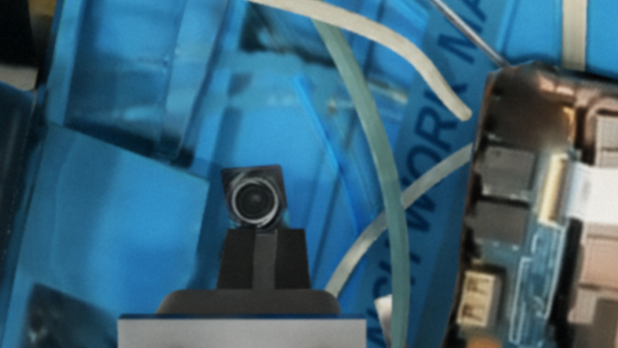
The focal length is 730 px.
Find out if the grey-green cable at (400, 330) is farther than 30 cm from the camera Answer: nope
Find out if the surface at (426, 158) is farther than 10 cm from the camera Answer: yep
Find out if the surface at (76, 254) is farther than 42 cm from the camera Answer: nope
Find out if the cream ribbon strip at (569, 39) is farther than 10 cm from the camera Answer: yep
